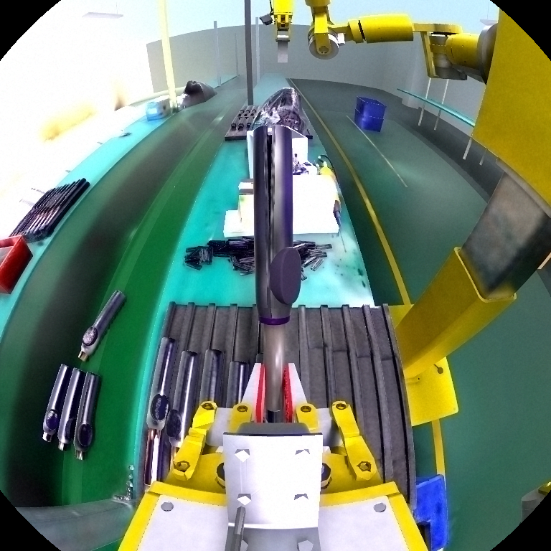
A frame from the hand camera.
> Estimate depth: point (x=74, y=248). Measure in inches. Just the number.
19.9
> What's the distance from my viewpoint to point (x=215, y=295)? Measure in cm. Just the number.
41.3
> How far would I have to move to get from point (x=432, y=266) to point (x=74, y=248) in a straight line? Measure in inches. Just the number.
75.3
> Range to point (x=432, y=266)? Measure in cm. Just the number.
144.0
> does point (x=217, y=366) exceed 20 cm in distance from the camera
yes
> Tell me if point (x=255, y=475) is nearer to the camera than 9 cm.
yes
